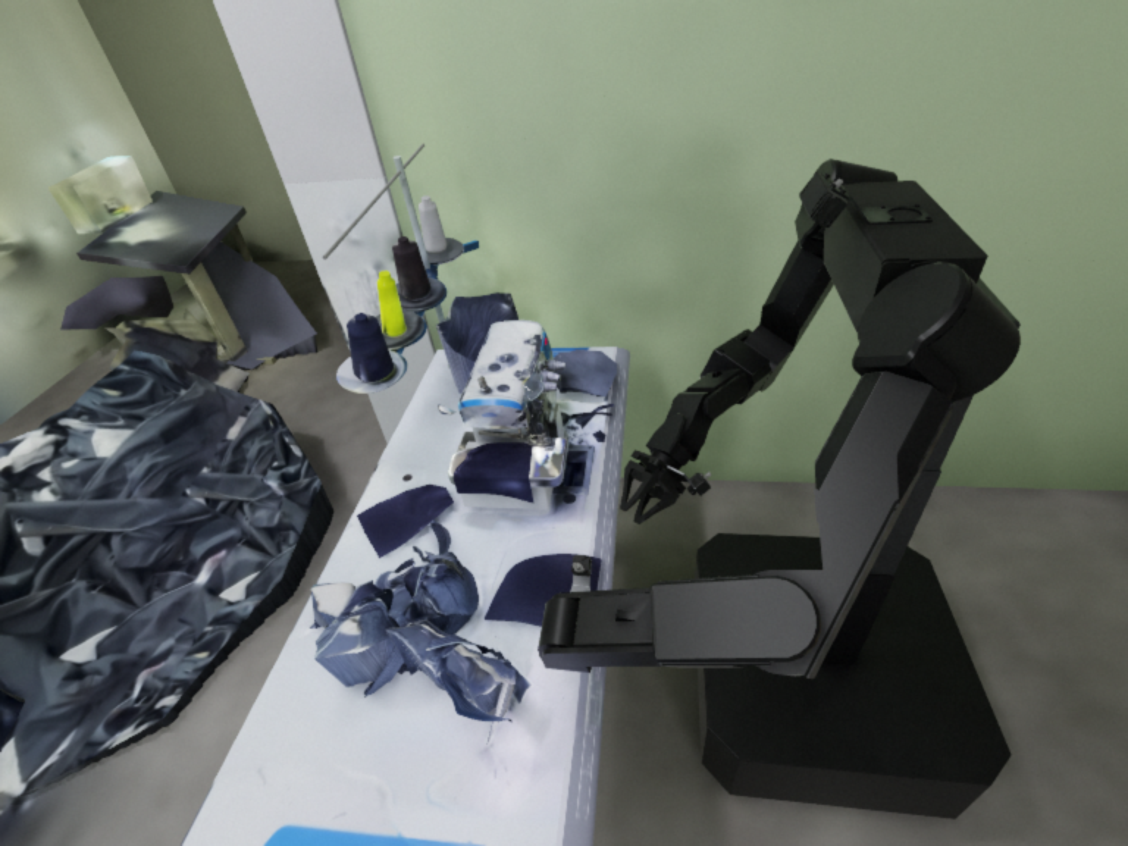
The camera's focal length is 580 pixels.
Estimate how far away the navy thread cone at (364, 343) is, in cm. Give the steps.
Physical size ≈ 12.7 cm
Endpoints: (354, 315), (378, 380)
Size in pixels = sqrt((378 - 354)^2 + (380 - 315)^2) = 69 px
Distance from the camera = focal length * physical size / size in pixels = 580 * 12.7 / 69 = 106.8 cm
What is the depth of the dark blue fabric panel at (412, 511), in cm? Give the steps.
Physical size ≈ 17.7 cm
Endpoints: (367, 537), (448, 492)
Size in pixels = sqrt((448 - 367)^2 + (537 - 492)^2) = 93 px
Distance from the camera = focal length * physical size / size in pixels = 580 * 17.7 / 93 = 110.4 cm
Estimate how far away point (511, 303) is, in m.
1.591
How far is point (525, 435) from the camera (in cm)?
111.0
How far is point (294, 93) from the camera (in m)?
1.452
